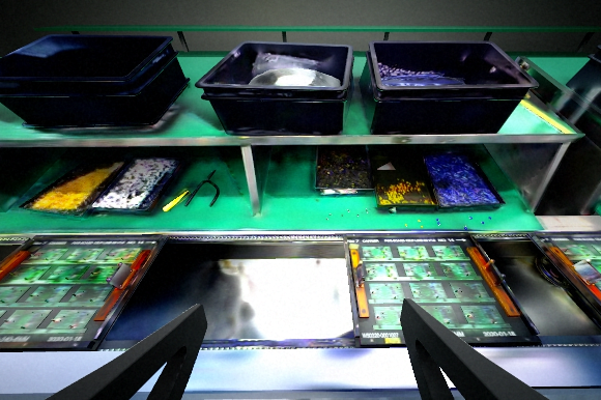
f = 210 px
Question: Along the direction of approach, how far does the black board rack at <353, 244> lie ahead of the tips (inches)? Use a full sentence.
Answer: Depth-wise, along the approach, the black board rack at <353, 244> lies in front of the fingers by 14 inches.

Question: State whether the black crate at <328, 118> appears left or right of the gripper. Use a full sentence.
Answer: To bring the tool in line with the black crate at <328, 118>, nudge it right.

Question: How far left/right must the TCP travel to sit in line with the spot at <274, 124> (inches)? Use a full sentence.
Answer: The lateral move that lines the hand up with the spot at <274, 124> is 4 inches to the left.

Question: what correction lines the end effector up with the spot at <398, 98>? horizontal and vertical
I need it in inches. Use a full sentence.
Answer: To center the spot at <398, 98> on the tool axis, the gripper moves 6 inches to the right and 5 inches up.

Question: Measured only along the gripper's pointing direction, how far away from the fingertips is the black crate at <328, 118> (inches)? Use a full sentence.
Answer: Looking down the gripper's axis, the fingertips are behind the black crate at <328, 118> by 16 inches.

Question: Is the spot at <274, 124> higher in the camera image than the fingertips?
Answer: Yes.

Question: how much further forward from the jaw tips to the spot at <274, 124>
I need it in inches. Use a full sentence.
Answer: The fingertips would draw even with the spot at <274, 124> after a forward move of 16 inches.

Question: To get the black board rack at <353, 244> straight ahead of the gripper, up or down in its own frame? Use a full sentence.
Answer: In the gripper's own frame, the vertical direction toward the black board rack at <353, 244> is down.

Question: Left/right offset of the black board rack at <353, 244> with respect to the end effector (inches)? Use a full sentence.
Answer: The side-to-side move that centers the gripper on the black board rack at <353, 244> is 4 inches to the right.

